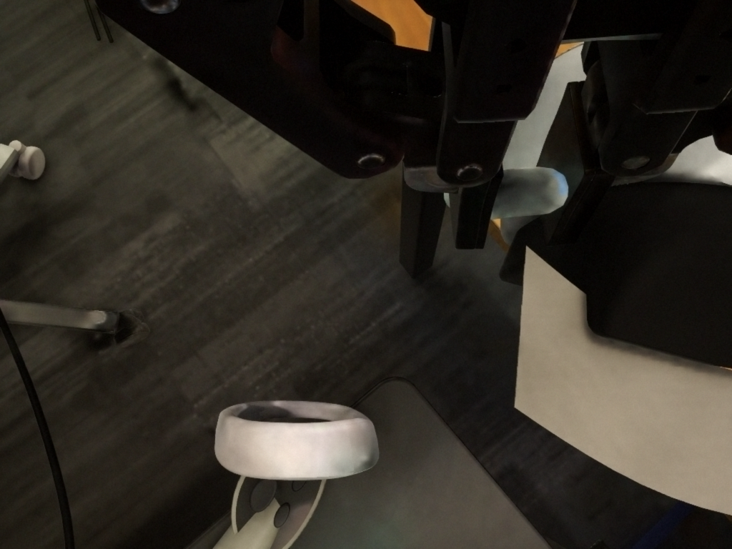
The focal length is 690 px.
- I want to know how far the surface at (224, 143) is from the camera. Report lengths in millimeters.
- 1288 mm
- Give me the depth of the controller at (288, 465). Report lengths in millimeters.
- 355 mm
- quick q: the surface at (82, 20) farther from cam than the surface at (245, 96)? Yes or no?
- yes
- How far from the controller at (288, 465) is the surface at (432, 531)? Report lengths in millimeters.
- 126 mm
